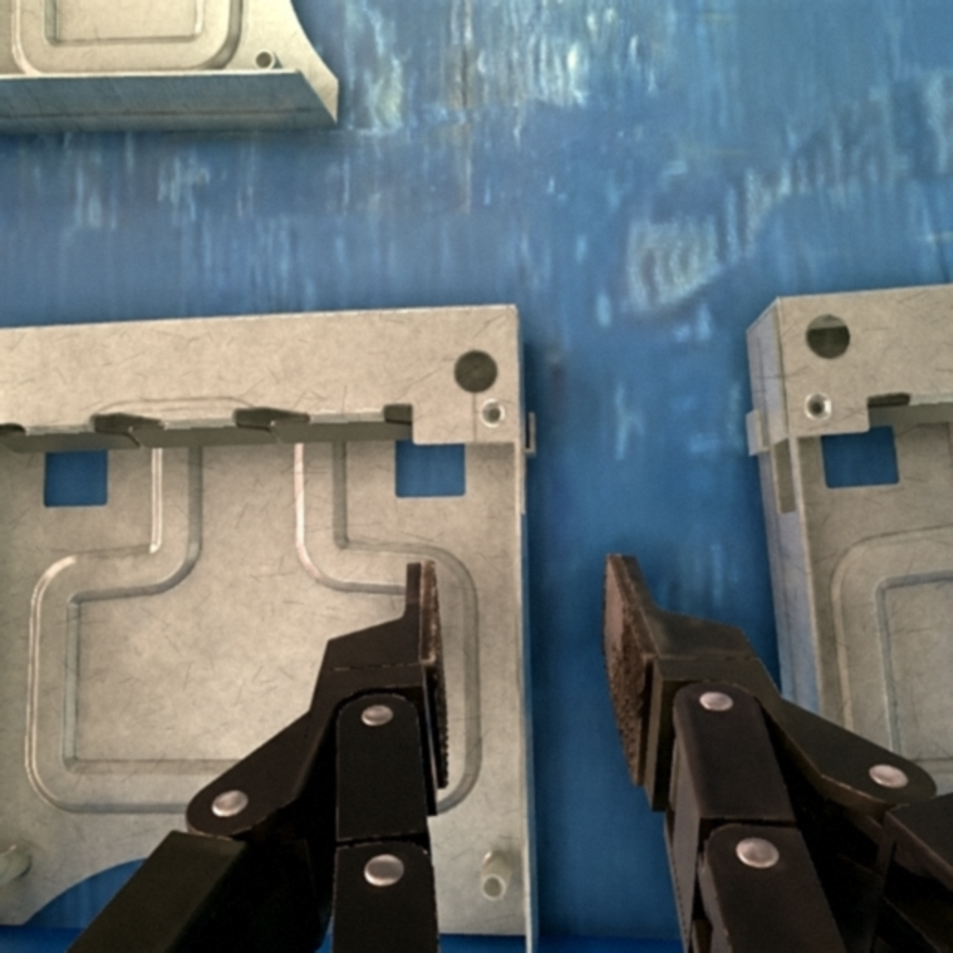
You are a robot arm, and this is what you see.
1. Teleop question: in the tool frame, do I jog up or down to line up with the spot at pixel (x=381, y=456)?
up
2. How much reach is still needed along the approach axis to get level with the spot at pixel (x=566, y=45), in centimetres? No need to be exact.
6 centimetres
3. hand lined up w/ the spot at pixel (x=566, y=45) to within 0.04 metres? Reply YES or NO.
NO
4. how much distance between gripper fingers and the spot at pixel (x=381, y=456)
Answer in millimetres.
42 millimetres
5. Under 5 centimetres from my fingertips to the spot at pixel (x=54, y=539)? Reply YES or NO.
NO
